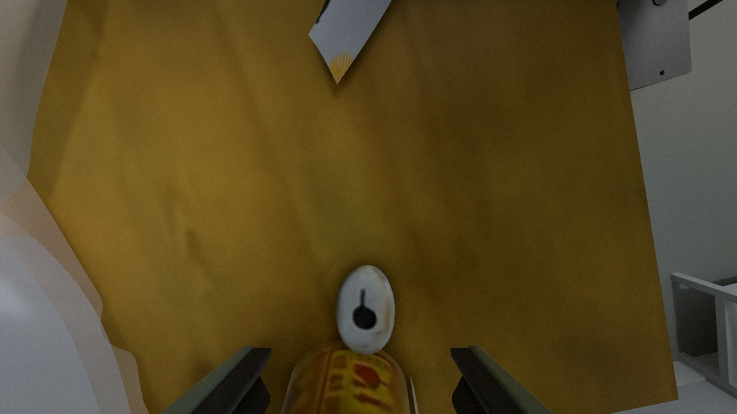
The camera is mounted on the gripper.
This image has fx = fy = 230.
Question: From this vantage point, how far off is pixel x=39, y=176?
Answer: About 14.1 cm.

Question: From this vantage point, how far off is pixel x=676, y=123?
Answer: About 85.1 cm.

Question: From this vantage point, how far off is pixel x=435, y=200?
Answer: About 14.4 cm.

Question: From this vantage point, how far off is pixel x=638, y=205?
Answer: About 14.5 cm.

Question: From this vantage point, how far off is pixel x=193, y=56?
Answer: About 13.1 cm.

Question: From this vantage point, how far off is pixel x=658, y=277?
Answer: About 15.1 cm.

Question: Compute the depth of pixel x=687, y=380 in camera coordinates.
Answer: About 91.7 cm.

